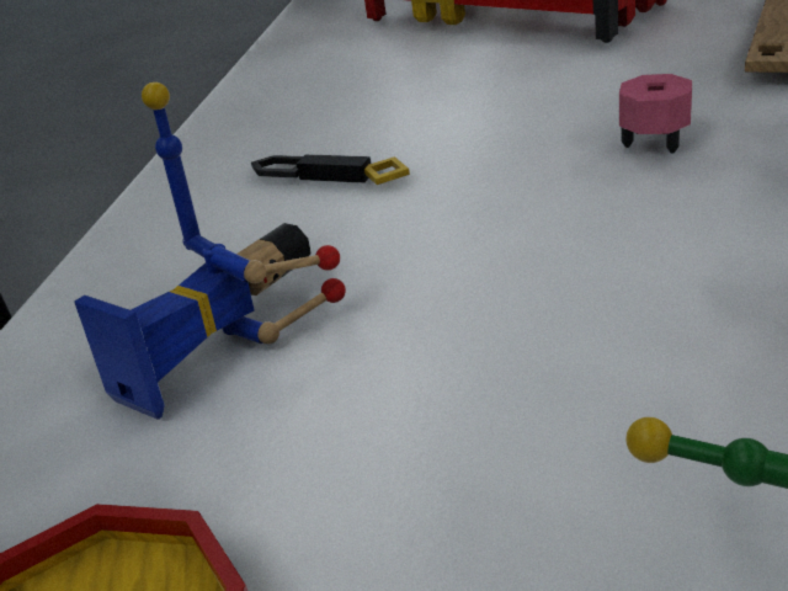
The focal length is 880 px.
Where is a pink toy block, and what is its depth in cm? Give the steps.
Position in the image: (651, 110)
Opposite edges: (619, 113), (690, 113)
Apparent span = 690 - 619 = 71 px
True span ~ 2.7 cm
Distance = focal length * true span / apparent span = 880 * 2.7 / 71 = 33.5 cm
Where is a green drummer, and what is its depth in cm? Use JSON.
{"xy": [746, 464], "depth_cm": 14.2}
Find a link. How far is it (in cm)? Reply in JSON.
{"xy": [304, 169], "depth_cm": 37.2}
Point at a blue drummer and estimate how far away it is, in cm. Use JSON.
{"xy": [228, 276], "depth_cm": 27.0}
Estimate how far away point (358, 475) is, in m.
0.224
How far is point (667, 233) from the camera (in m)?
0.299
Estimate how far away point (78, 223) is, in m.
2.183
